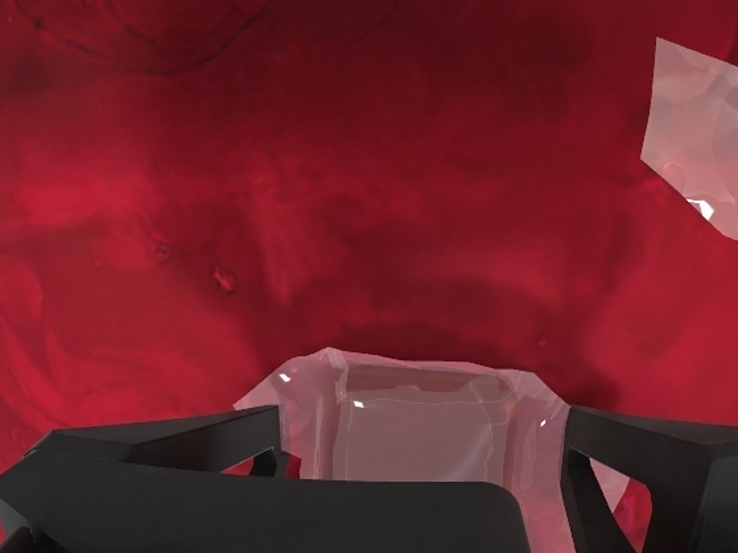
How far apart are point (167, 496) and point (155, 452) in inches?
0.60

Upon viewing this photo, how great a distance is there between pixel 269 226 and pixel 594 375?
94mm

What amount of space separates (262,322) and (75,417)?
8.0cm

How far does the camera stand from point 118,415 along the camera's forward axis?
0.164 m

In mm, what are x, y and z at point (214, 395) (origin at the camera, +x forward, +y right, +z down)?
(158, -46, 35)

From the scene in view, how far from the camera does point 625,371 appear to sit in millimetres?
141

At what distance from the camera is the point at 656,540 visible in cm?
7.4

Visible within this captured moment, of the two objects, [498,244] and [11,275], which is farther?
[11,275]

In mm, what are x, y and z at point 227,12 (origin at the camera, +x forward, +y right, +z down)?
(131, -38, -68)

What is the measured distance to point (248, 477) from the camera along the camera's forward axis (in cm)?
6.5

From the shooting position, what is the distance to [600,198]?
12.5cm

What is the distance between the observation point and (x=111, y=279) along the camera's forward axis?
150mm

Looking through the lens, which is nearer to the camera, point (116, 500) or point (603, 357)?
point (116, 500)

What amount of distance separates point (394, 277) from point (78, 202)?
9.0 cm

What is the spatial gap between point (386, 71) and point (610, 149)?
56mm

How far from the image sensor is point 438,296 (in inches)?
5.43

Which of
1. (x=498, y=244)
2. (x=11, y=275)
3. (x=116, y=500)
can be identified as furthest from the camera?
(x=11, y=275)

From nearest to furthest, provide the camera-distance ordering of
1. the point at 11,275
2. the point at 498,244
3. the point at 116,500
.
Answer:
the point at 116,500
the point at 498,244
the point at 11,275

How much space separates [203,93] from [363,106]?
0.136 feet

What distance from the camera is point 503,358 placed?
14.3 centimetres

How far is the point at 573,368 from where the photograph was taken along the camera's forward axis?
0.465 ft

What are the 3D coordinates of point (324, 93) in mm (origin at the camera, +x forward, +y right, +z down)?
(129, -11, -44)

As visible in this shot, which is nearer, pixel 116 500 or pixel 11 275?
pixel 116 500
